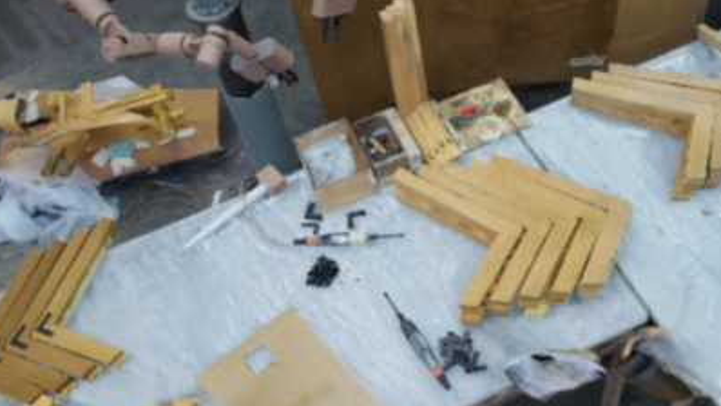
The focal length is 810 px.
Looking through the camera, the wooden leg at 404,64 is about 2.55 meters away.
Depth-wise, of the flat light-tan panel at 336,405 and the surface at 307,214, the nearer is the flat light-tan panel at 336,405.
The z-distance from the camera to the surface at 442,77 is 3.48 meters.
